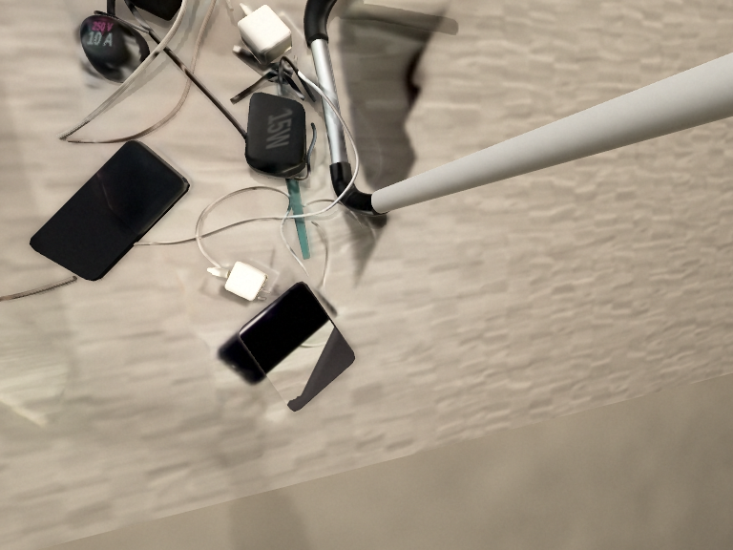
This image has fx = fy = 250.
Q: is the black rounded gadget at 104,33 nearer to camera compared to the spot at 157,532
A: Yes.
Q: Check whether the distance from the camera to the white charger at 257,31 exceeds 50 cm.
A: No.
Q: Report the depth difference of the spot at 575,419 with respect to the spot at 172,116. (Unit: centimetres) Reply in plain English.
A: About 20.4 cm.
Q: Distance of the spot at 148,541 from the lens in centimetres? Reply in plain English.
A: The spot at 148,541 sits about 36.2 cm away.
Q: Distance, the black phone at 85,234 to the white charger at 257,31 in centimetres? Reply in plain English.
A: Around 32.0 cm, point to point.
Q: how far the black rounded gadget at 104,33 from the spot at 172,116
(Unit: centimetres) Reply in plain English.
A: I'd say 8.8 cm.
Q: Tell me how far into the scene the black phone at 85,234 sits, measured from the camera. (Unit: centimetres) Reply in plain English.
A: 30.2 cm, roughly.
